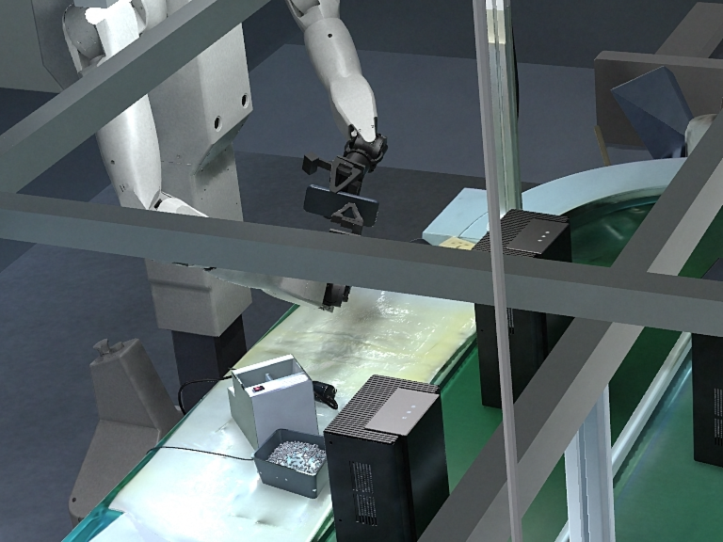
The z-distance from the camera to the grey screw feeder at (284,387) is 3.7 m.
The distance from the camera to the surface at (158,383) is 4.4 m.
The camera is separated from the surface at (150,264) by 4.1 m.
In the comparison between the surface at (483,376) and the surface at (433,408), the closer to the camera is the surface at (433,408).
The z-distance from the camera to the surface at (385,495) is 3.2 m.
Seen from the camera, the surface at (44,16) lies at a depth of 3.9 m.
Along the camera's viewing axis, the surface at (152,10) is 3.8 m out.
